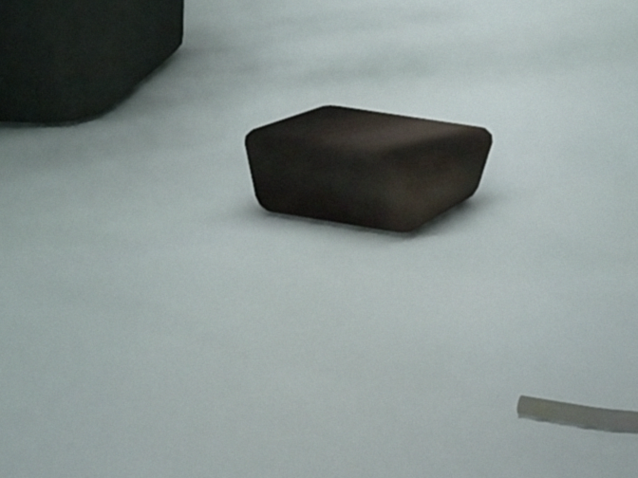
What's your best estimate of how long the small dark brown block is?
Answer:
73 millimetres.
